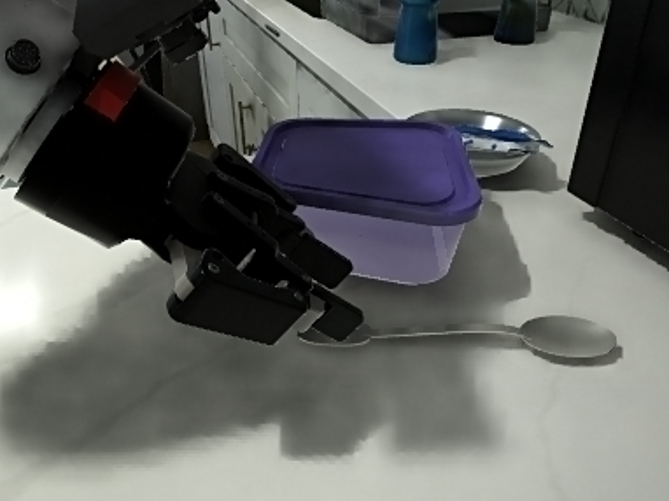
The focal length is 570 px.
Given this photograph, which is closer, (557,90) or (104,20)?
(104,20)

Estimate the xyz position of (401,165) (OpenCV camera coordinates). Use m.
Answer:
(0.049, -0.061, 0.406)

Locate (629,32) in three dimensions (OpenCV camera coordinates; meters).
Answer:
(0.202, -0.149, 0.378)

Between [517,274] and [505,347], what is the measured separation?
3.24 inches

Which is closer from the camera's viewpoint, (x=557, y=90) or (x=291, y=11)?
(x=557, y=90)

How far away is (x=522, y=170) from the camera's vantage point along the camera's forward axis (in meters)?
0.558

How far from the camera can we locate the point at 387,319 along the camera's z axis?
369mm

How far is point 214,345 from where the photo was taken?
0.350m

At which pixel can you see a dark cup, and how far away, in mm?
(521, 32), 987 mm

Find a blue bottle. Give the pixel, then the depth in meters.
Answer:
(422, 7), 0.842 meters

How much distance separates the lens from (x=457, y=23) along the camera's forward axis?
1020 mm

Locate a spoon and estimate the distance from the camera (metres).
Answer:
(584, 340), 0.345 metres

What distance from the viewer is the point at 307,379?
0.326 m

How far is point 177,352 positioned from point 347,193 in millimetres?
143

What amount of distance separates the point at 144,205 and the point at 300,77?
37.23 inches

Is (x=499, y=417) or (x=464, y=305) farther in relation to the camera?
(x=464, y=305)

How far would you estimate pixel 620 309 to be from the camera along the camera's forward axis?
37.5 centimetres

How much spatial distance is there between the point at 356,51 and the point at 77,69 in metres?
0.773

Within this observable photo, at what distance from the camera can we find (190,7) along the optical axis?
0.607 ft

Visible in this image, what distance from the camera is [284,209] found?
0.344 meters
